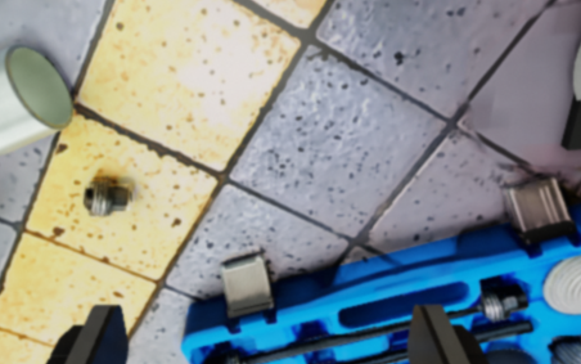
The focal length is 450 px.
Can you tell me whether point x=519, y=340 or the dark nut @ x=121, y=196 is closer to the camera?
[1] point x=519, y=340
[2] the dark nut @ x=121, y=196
2
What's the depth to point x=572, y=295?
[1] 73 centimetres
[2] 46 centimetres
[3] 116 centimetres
2
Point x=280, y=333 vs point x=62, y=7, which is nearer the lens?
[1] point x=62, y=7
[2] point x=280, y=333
1
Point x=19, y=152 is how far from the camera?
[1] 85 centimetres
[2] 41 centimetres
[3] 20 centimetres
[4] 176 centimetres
2
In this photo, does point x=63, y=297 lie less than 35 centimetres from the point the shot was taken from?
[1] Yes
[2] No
2
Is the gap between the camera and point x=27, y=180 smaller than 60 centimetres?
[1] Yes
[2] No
1
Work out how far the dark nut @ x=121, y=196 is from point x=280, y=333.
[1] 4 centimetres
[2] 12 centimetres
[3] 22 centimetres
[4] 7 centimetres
3
